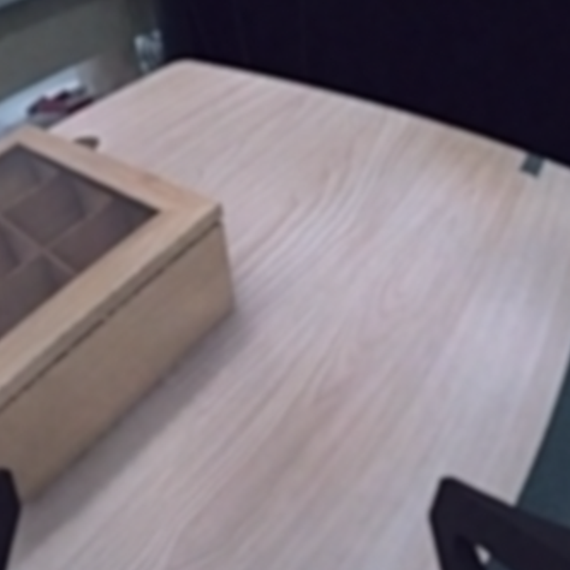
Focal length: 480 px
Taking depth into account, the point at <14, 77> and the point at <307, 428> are 1722 mm apart.
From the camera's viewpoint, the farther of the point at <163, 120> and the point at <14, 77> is the point at <14, 77>.
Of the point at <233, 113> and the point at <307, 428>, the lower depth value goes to the point at <307, 428>.
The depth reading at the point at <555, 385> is 273 mm.
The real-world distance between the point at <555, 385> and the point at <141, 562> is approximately 263 mm.
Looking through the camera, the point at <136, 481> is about 243 mm away.
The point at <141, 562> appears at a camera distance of 212 mm.
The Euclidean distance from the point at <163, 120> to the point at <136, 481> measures 420 mm.
